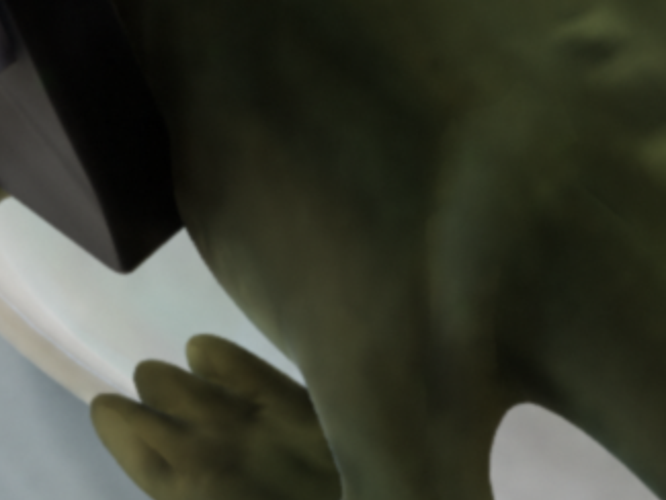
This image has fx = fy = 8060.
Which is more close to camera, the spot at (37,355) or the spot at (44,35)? The spot at (44,35) sits closer.
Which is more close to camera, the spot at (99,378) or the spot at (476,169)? The spot at (476,169) sits closer.
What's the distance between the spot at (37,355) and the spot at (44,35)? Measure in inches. Around 4.3 in.
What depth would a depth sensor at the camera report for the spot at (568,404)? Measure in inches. I'd say 21.5 in.
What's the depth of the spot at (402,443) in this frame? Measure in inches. I'd estimate 21.6 in.
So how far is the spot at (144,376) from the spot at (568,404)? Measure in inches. roughly 1.7 in
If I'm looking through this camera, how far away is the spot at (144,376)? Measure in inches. Estimated at 22.8 in.
